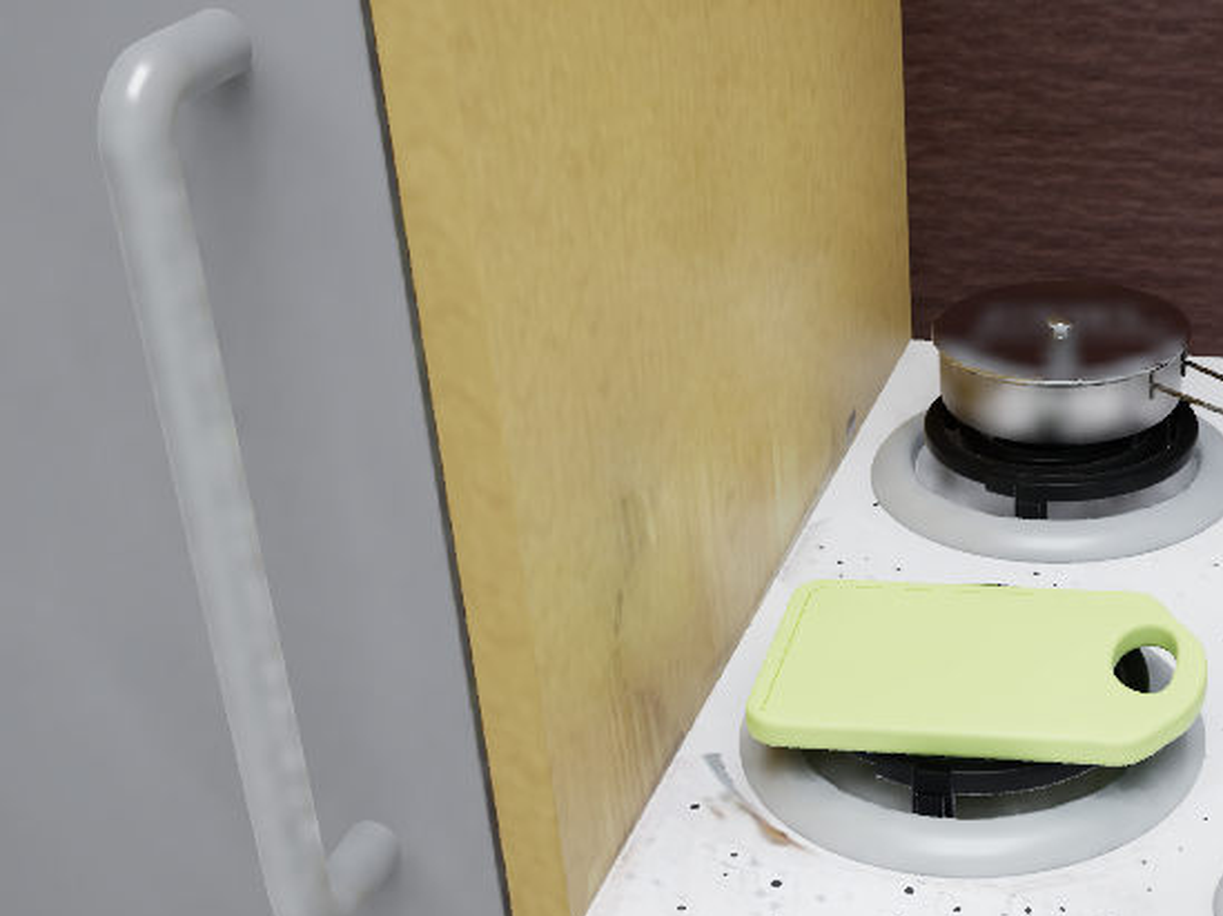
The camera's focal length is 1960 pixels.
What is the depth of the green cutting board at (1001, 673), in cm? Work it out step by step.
Actual span ≈ 11.9 cm
Edge pixels: (762, 663), (1206, 682)
Span in pixels = √((1206 − 762)² + (682 − 663)²) = 444 px
Distance from the camera = focal length × actual span ÷ span in pixels = 1960 × 11.9 ÷ 444 = 52.5 cm
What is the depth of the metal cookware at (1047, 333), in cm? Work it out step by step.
Actual span ≈ 9.0 cm
Edge pixels: (931, 333), (1191, 333)
Span in pixels = 1191 − 931 = 260 px
Distance from the camera = focal length × actual span ÷ span in pixels = 1960 × 9.0 ÷ 260 = 67.8 cm
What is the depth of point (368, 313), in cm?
41.4
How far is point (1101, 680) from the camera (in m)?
0.518
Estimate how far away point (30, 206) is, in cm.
42.3
